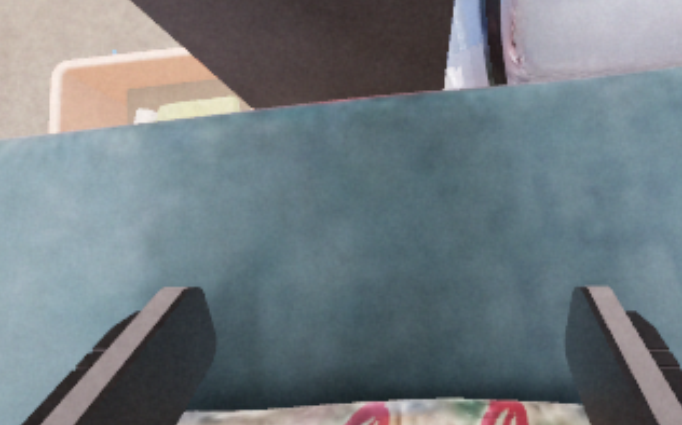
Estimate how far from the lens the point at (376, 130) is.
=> 13.5 centimeters
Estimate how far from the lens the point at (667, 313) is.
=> 11.0 centimeters
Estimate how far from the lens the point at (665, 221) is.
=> 11.3 centimeters
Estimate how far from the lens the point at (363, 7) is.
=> 19.0 centimeters
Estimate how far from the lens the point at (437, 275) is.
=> 12.6 centimeters
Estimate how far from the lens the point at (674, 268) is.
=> 11.1 centimeters
